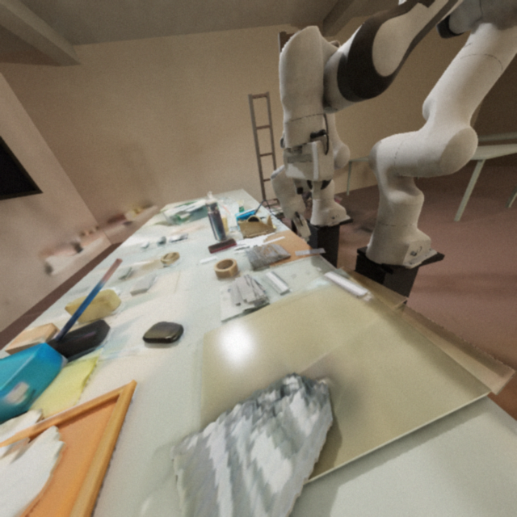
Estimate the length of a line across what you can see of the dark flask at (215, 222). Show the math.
True span ≈ 17.0 cm
Edge pixels: (213, 212), (220, 239)
Span in pixels = √((220 - 213)² + (239 - 212)²) = 28 px
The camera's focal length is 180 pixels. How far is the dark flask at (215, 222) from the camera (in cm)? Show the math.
Depth = focal length × true span / span in pixels = 180 × 17.0 / 28 = 109.3 cm
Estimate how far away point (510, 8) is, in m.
0.36
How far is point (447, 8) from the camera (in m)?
0.29
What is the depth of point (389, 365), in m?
0.35
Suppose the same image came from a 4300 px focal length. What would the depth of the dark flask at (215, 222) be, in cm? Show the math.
Depth = focal length × true span / span in pixels = 4300 × 17.0 / 28 = 2610.7 cm
